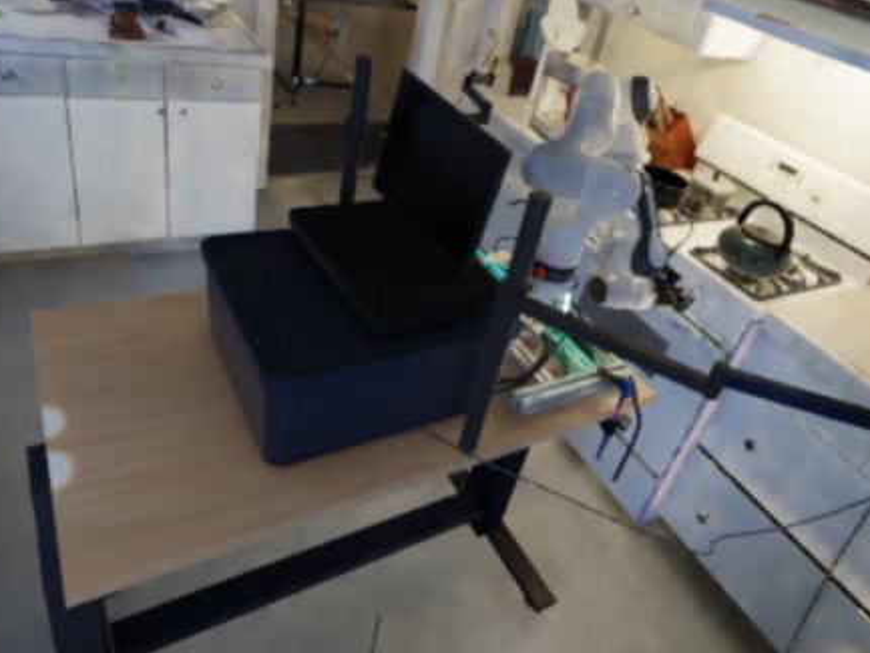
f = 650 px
For a two-finger grasp, how wide is the dark green kettle at [736, 258], in m? Reply in plain English. About 0.21 meters across.
camera to the dark green kettle at [736, 258] distance pls
Give it in m. Reply in plain English. That's 1.83 meters.
